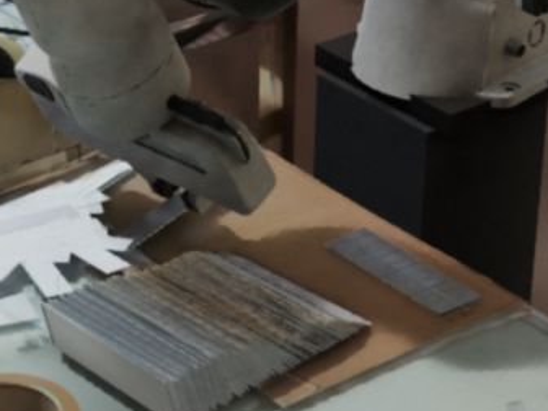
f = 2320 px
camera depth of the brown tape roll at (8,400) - 5ft
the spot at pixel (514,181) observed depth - 7ft
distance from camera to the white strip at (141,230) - 6ft
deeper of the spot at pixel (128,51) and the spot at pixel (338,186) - the spot at pixel (338,186)
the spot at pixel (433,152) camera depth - 6ft
